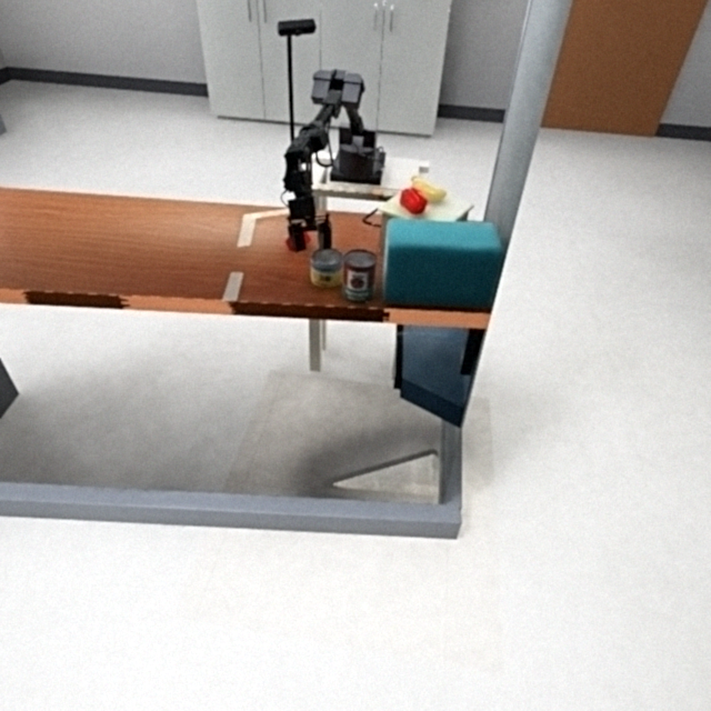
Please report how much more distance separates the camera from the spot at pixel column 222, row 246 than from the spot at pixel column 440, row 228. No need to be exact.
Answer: 0.2 m
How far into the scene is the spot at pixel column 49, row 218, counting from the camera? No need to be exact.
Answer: 1.3 m
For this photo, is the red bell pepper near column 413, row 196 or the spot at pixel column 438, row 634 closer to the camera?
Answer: the red bell pepper near column 413, row 196
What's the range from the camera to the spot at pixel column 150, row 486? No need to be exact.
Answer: 1.6 m
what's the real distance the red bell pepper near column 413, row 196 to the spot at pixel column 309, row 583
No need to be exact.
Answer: 1.0 m
